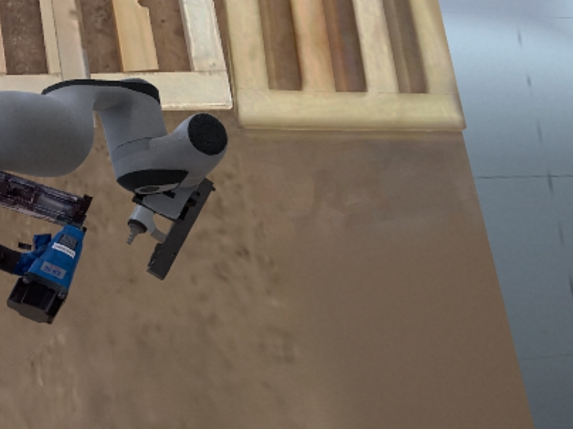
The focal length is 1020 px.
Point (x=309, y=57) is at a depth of 2.26 metres.
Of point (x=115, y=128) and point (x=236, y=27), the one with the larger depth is point (x=236, y=27).
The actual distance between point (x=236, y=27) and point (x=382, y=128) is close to 0.39 metres.
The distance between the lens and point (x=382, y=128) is 2.28 metres.
